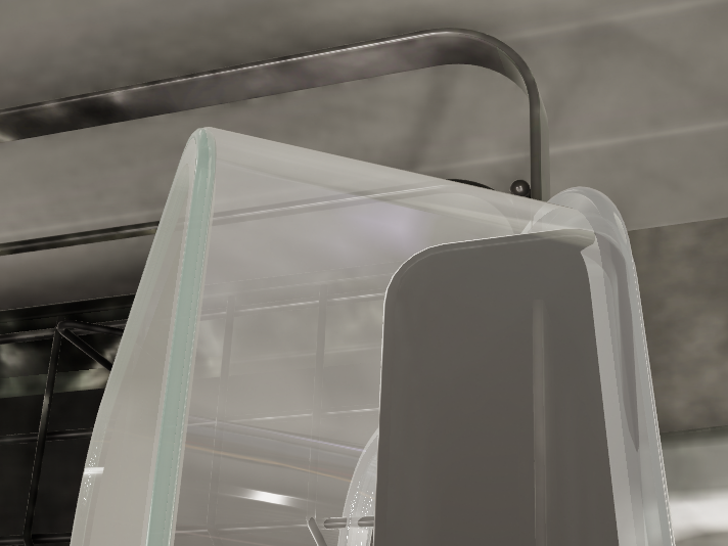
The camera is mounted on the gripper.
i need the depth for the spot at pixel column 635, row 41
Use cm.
27.8 centimeters
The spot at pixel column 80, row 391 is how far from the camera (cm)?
35.2 centimeters
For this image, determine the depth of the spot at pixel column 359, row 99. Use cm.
30.0 centimeters
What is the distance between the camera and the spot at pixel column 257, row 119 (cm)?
30.9 centimeters
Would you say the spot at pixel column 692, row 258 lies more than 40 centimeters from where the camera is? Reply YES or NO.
NO
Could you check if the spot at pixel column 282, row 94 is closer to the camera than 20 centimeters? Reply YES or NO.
NO
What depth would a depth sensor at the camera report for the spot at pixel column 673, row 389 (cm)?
32.6 centimeters
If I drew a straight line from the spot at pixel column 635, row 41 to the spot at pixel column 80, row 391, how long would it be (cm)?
18.7 centimeters
